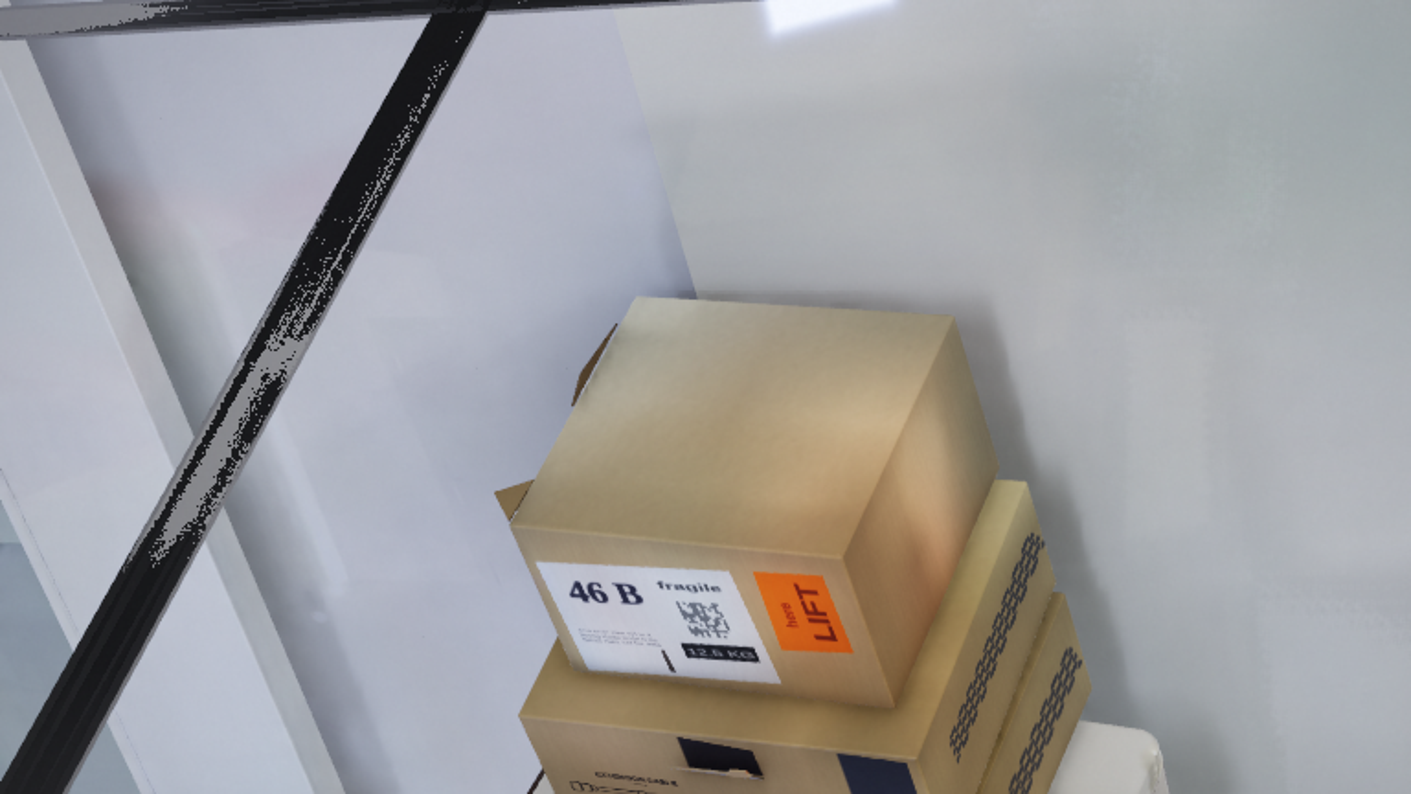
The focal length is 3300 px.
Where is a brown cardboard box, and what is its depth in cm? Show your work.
Location: (710, 484)
Endpoints: (541, 466), (977, 518)
Apparent span = √((977 − 541)² + (518 − 466)²) = 439 px
True span ≈ 31.7 cm
Depth = focal length × true span ÷ apparent span = 3300 × 31.7 ÷ 439 = 238.3 cm
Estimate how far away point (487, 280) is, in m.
2.541
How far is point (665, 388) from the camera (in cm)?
236.6
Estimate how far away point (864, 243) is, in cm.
241.9
